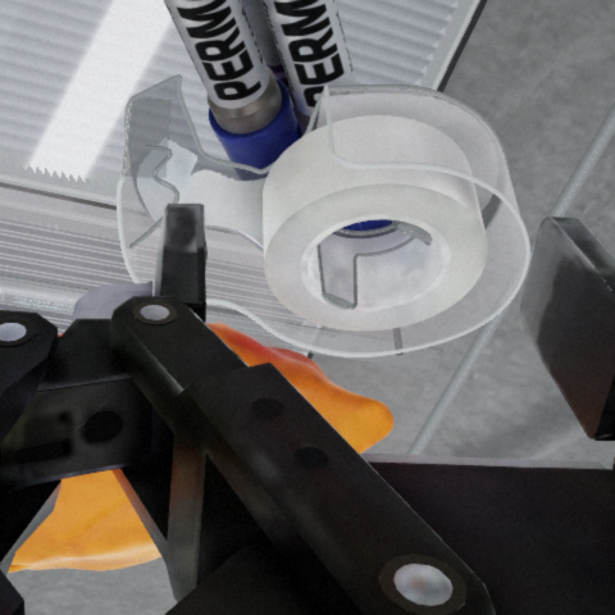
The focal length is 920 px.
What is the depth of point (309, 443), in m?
0.092
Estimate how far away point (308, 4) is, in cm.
16.1
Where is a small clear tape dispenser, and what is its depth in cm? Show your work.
Location: (258, 227)
Edges: (116, 209), (525, 227)
Size in the image = sqrt((525 - 116)^2 + (227 - 209)^2) = 409 px
True size: about 8.3 cm
Distance from the camera = focal length * true size / size in the image = 920 * 8.3 / 409 = 18.7 cm
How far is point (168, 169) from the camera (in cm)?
18.8
